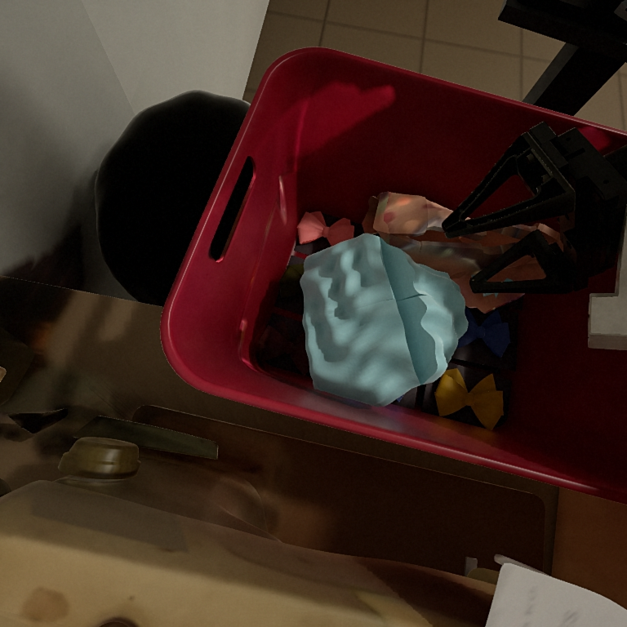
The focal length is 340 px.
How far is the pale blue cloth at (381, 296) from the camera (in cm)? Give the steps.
True span ≈ 14.3 cm
Edge pixels: (374, 235), (394, 399)
Span in pixels = sqrt((394 - 374)^2 + (399 - 235)^2) = 165 px
Depth = focal length * true span / span in pixels = 340 * 14.3 / 165 = 29.5 cm
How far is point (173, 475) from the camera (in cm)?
30.2
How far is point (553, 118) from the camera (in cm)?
28.1
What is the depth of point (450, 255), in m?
0.337
